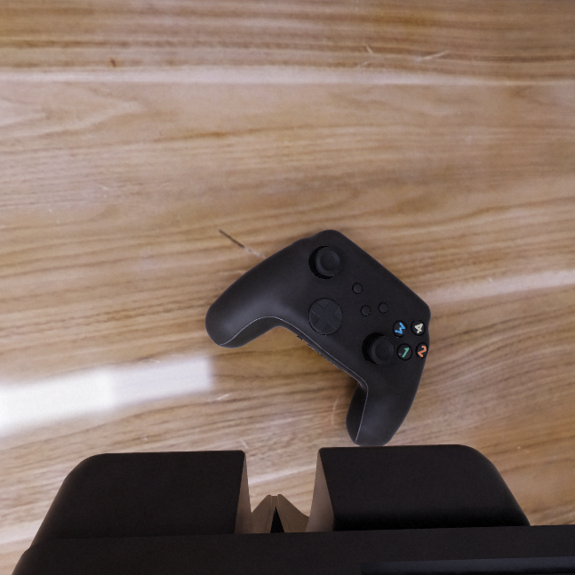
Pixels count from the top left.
Which is closest to the camera between pixel (x=571, y=147) and the black game controller at (x=365, y=319)?
[a] the black game controller at (x=365, y=319) [b] pixel (x=571, y=147)
Answer: a
Say whether pixel (x=306, y=283) sits closer to the lens than pixel (x=569, y=299) does.
[a] Yes [b] No
Answer: a
For this image, is the camera closer to pixel (x=375, y=205) or not, when compared with pixel (x=360, y=362)?
[a] No [b] Yes
Answer: a
distance from camera to pixel (x=526, y=387)?
[a] 17.6 centimeters [b] 37.0 centimeters [c] 8.3 centimeters [d] 77.9 centimeters
Answer: b
What depth would a depth sensor at the camera report for pixel (x=159, y=319)?
[a] 19.3 centimeters [b] 8.7 centimeters [c] 28.8 centimeters [d] 13.0 centimeters
Answer: c
Work out how far pixel (x=569, y=299) is from the black game controller at (x=365, y=319).
[a] 22.3 centimeters [b] 10.3 centimeters [c] 48.1 centimeters [d] 103.8 centimeters
Answer: a
